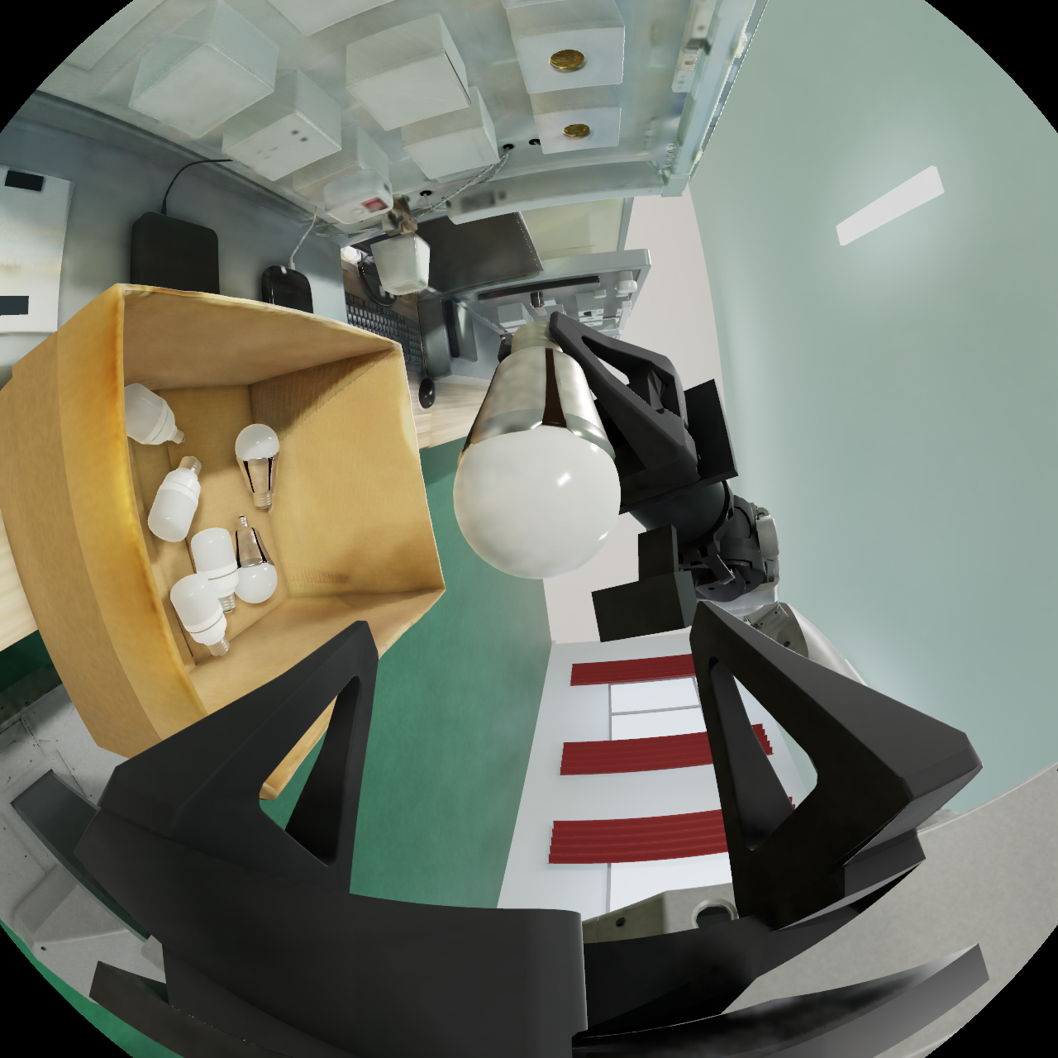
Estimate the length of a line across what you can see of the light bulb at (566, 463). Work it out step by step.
Actual size ≈ 5.5 cm
Edges: (472, 424), (619, 486)
Apparent size = √((619 − 472)² + (486 − 424)²) = 160 px
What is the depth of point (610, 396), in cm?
18.3
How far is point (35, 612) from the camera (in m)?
0.209
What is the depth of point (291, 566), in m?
0.576
